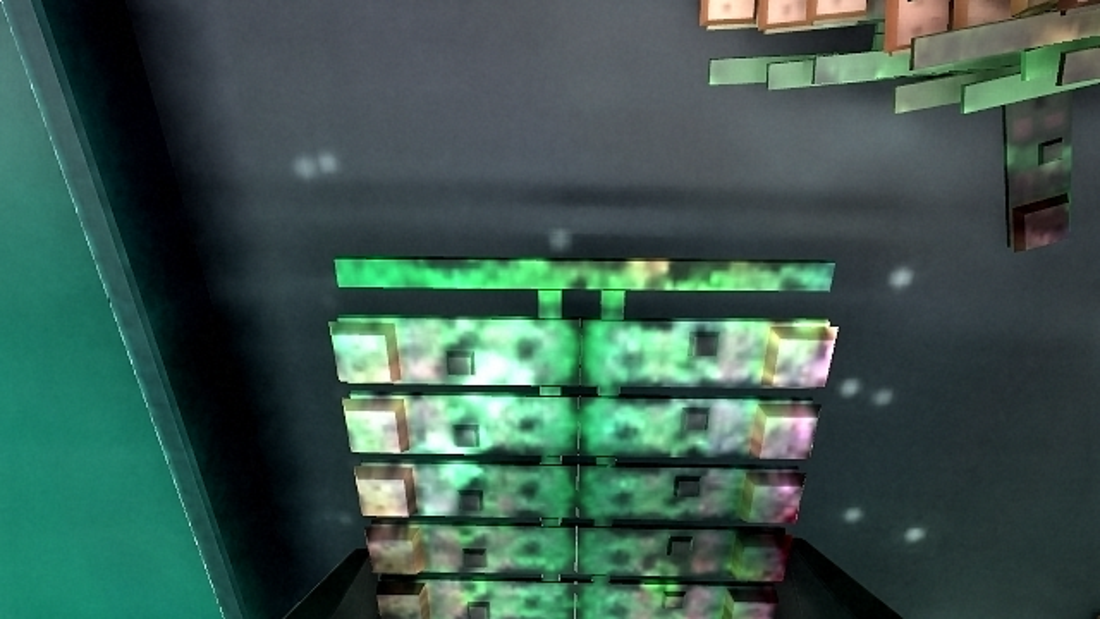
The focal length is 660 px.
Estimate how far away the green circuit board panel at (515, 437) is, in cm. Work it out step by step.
Actual size ≈ 6.4 cm
Endpoints: (349, 437), (814, 437)
Apparent size = 814 − 349 = 465 px
Distance from the camera = focal length × actual size ÷ apparent size = 660 × 6.4 ÷ 465 = 9.1 cm
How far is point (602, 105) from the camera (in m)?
0.11
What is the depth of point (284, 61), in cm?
10.7
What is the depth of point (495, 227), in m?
0.12
